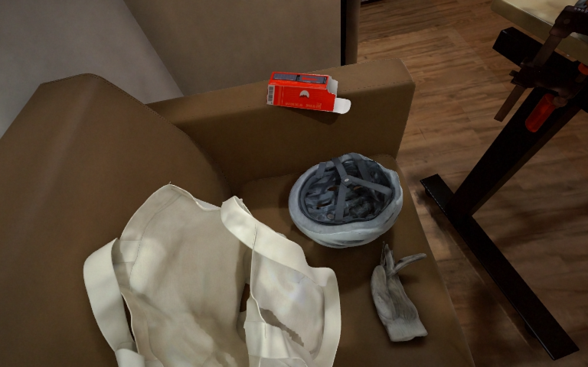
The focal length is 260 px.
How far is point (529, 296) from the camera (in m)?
0.835
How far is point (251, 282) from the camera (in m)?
0.290
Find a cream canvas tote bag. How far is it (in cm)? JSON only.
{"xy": [188, 251], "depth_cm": 47.0}
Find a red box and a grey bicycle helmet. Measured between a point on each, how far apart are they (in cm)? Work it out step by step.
Red box: pixel (282, 94), depth ≈ 56.2 cm
Grey bicycle helmet: pixel (370, 209), depth ≈ 60.7 cm
Difference in the image plane ≈ 33.0 cm
Depth difference = 60.7 - 56.2 = 4.5 cm
Total distance = √(difference in the image plane² + depth difference²) = √(33.0² + 4.5²) = 33.3 cm
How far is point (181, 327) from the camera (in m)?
0.388
